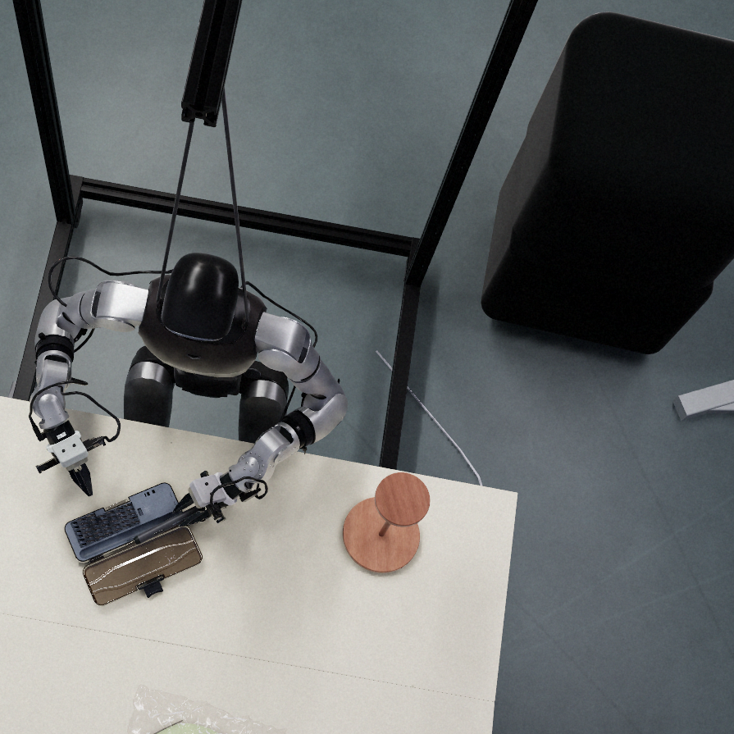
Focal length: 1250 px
Is the camera more than 1 meter away from pixel x=294, y=645?
(A) No
(B) Yes
Answer:
(B) Yes
How far is the brown wooden stand @ x=380, y=535 from where the picture was taken?
(A) 8.31 meters
(B) 2.30 meters
(C) 4.37 meters
(D) 1.21 meters
Answer:
(B) 2.30 meters
Which is the more distant of pixel x=710, y=354 and pixel x=404, y=667?
(A) pixel x=404, y=667
(B) pixel x=710, y=354
Answer:
(B) pixel x=710, y=354
does pixel x=462, y=395 sit closer to the lens than pixel x=1, y=400 does
(A) Yes
(B) No
Answer:
(B) No
Give me the depth of the screwdriver bit case @ x=152, y=508.
(A) 2.26 meters
(B) 4.22 meters
Answer:
(A) 2.26 meters
